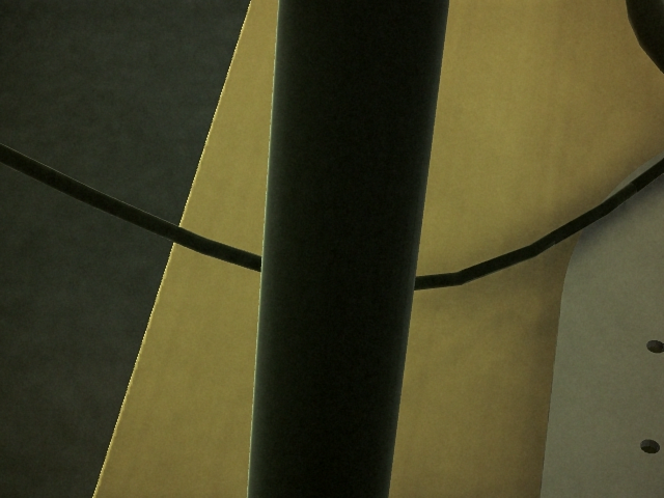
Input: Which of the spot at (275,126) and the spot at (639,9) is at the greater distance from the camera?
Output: spot at (639,9)
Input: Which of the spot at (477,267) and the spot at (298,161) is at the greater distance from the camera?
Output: spot at (477,267)
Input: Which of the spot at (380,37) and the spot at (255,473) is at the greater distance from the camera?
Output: spot at (255,473)
